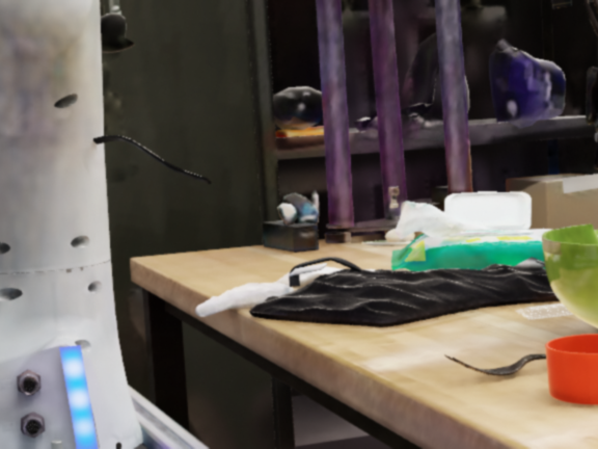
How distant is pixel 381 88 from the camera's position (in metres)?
2.11

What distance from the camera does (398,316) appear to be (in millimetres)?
1274

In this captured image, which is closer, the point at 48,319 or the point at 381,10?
the point at 48,319

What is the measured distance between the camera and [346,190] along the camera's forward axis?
2036 millimetres

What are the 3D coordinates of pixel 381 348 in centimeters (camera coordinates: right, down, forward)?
(7.4, 11.1, 116.3)

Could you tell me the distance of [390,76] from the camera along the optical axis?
2.10 meters

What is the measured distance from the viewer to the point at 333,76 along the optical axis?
2.02 m

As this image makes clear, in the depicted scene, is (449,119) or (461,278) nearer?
(461,278)

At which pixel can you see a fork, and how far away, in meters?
(524, 360), 1.022 meters

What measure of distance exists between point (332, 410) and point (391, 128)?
91.2cm

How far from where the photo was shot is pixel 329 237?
6.706ft

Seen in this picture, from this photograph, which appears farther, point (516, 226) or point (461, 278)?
point (516, 226)

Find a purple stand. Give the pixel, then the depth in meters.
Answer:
(336, 87), 2.019 meters

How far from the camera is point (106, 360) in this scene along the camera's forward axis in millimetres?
979

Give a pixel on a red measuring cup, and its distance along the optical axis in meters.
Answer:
(575, 378), 0.907 meters

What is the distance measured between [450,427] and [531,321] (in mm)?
366

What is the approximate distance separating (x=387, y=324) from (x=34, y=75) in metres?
0.50

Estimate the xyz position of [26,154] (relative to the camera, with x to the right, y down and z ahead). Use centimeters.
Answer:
(-19.3, -5.0, 93.2)

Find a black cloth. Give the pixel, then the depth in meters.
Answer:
[451,291], 1.355 meters

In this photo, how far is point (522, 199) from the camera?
65.68 inches

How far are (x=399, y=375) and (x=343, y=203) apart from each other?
1.00 m
